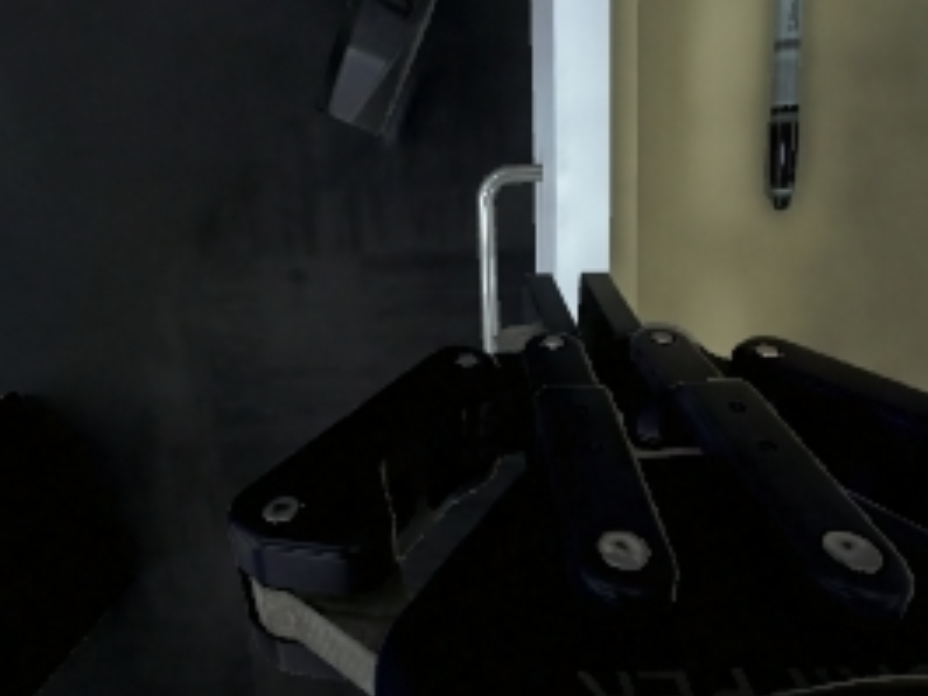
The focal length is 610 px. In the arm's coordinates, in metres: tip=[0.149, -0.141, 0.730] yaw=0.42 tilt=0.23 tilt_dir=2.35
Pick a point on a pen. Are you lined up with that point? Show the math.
Pen: pixel (789, 92)
Where the gripper would land: (510, 190)
Offset right in the image ≈ 0.122 m
Offset up in the image ≈ 0.068 m
Image right, in the arm's axes = (cos(yaw), sin(yaw)) = (cos(0.42), sin(0.42)) = (0.913, 0.408)
Image up, in the arm's axes = (-sin(yaw), cos(yaw)) = (-0.408, 0.913)
Move = offset right × image right + offset up × image up = 0.122 × (0.913, 0.408) + 0.068 × (-0.408, 0.913) = (0.084, 0.112) m
Goal = tip + move = (0.149, -0.141) + (0.084, 0.112) = (0.233, -0.029) m
Length of the move = √(0.084² + 0.112²) = 0.140 m
Lined up (within 0.02 m)? 0.140 ≥ 0.02, so no
